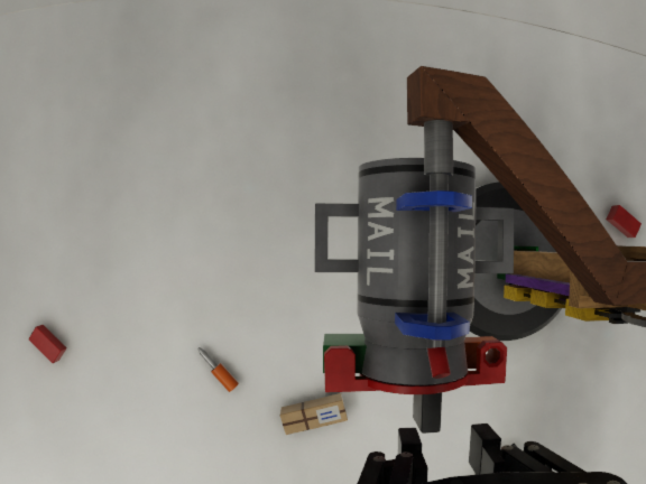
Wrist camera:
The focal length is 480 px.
The parcel at pixel 324,415 has a depth from the camera of 45 cm.
In the pointing direction, the distance still to close between the jaws and the spot at 279,394 is 28 cm.
The remaining forward travel before the fingers are even with the spot at 307,90 is 29 cm.
In the photo, the parcel at pixel 324,415 is found to the left of the gripper.
Before approaching the spot at 195,214, the arm must first move 19 cm to the left and 11 cm up.
